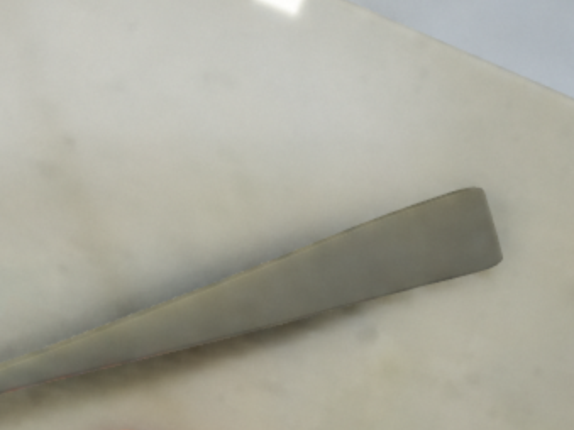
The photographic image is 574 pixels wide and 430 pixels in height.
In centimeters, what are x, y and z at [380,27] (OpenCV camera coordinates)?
(1.9, -4.0, 17.1)

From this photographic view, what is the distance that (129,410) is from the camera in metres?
0.170

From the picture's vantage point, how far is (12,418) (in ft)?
0.551

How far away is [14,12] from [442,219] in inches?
3.97

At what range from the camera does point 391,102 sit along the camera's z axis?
0.172 meters

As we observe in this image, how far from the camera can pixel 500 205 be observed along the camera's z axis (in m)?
0.175

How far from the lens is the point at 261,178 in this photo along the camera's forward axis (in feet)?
0.558

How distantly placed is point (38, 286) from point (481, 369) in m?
0.098

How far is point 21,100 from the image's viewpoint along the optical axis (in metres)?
0.164

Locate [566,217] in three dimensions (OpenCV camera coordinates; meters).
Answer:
(0.059, 0.001, 0.177)

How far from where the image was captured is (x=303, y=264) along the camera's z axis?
165 mm

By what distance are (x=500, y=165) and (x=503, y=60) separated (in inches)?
6.85

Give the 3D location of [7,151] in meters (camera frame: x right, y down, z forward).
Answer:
(-0.060, -0.014, 0.165)

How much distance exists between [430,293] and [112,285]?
0.069 meters

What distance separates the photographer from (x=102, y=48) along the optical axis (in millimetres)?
165

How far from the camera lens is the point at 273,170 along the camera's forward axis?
0.170 meters

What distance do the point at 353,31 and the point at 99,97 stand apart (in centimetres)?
5.6
